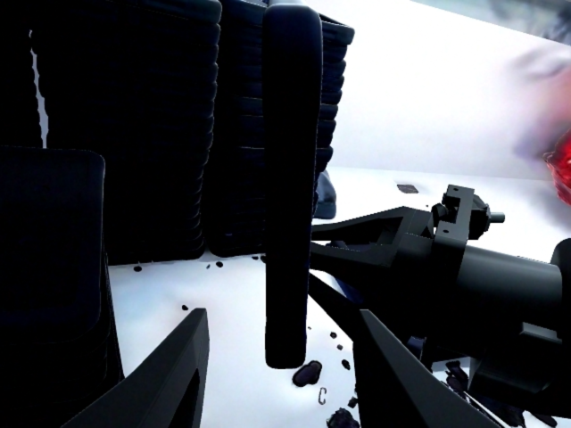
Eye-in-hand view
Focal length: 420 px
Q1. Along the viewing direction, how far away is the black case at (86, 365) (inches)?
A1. The black case at (86, 365) lies at roughly 9.4 in from the camera.

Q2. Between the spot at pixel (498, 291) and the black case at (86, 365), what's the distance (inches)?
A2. The spot at pixel (498, 291) and the black case at (86, 365) are 8.7 in apart.

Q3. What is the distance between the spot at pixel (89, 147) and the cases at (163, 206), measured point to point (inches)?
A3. The spot at pixel (89, 147) and the cases at (163, 206) are 4.0 in apart.

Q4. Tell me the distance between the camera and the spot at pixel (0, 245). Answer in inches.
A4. The spot at pixel (0, 245) is at a depth of 9.8 in.

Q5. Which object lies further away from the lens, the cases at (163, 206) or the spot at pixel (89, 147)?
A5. Given the cases at (163, 206) and the spot at pixel (89, 147), the farther one from the lens is the cases at (163, 206).

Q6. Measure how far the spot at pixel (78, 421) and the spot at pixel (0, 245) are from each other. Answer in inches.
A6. In the real scene, the spot at pixel (78, 421) and the spot at pixel (0, 245) are separated by 9.2 in, point to point.

